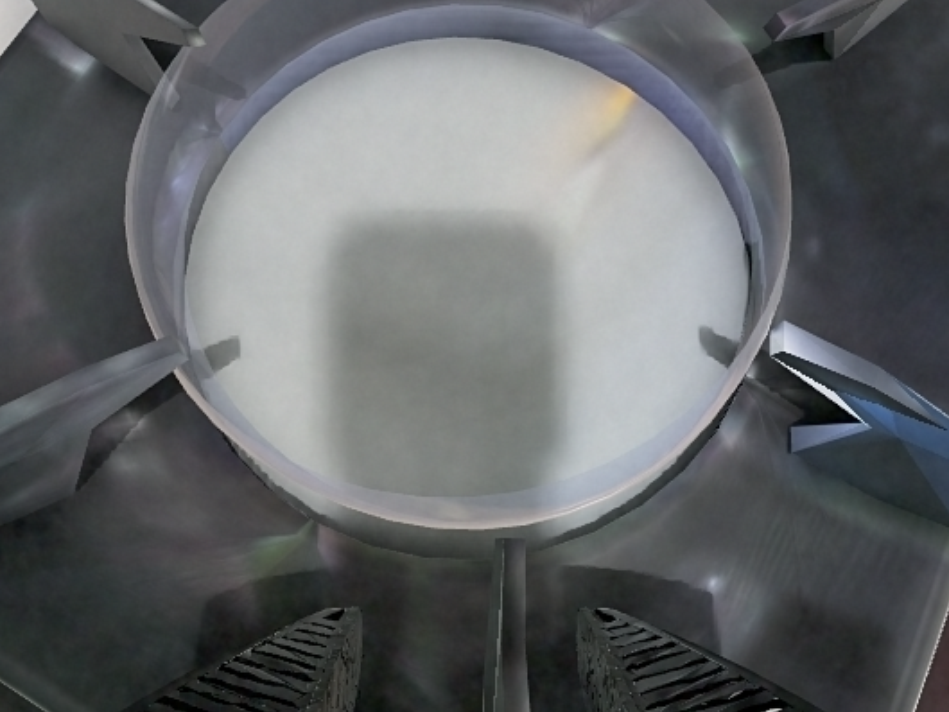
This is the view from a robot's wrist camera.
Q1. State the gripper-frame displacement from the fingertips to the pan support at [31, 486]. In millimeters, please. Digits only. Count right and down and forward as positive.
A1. (-80, -18, 16)

